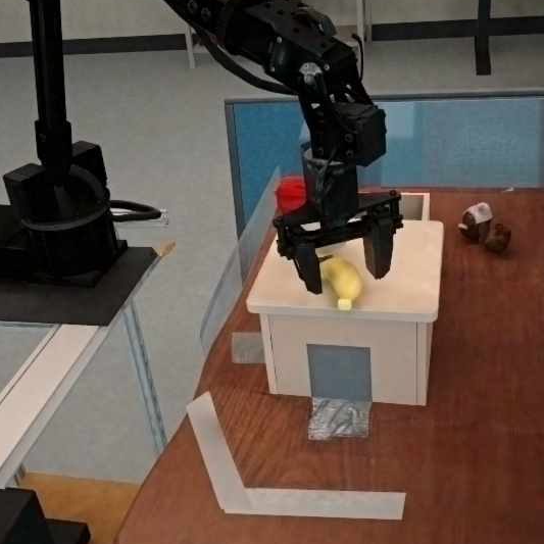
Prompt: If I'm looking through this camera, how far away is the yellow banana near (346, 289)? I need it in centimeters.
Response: around 55.4 centimetres

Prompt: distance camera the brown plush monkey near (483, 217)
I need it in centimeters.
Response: around 81.6 centimetres

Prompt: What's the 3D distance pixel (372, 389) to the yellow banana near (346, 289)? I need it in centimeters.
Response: around 10.6 centimetres

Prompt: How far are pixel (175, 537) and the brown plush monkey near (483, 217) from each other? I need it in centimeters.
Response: around 49.5 centimetres

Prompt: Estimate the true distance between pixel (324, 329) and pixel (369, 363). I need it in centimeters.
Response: around 4.9 centimetres

